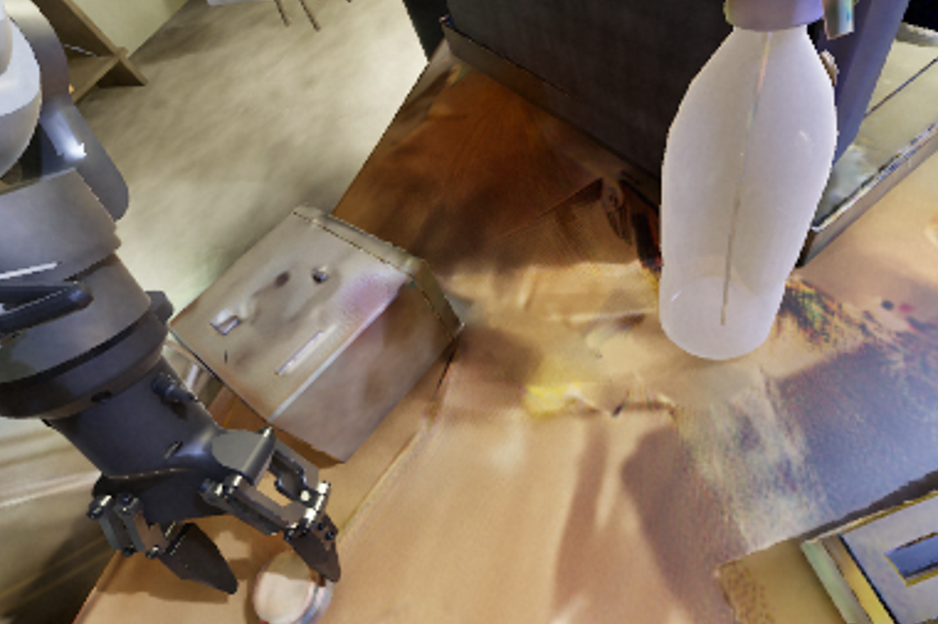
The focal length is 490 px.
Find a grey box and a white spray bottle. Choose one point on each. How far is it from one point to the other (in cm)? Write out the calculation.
Grey box: pixel (299, 361), depth ≈ 32.0 cm
White spray bottle: pixel (736, 233), depth ≈ 24.1 cm
Offset across the image ≈ 25.8 cm
Depth offset = 32.0 - 24.1 = 7.9 cm
Distance = √(offset across the image² + depth offset²) = √(25.8² + 7.9²) = 27.0 cm
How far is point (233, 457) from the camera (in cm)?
24.5
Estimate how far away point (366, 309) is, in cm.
33.3
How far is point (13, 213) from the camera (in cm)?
16.9
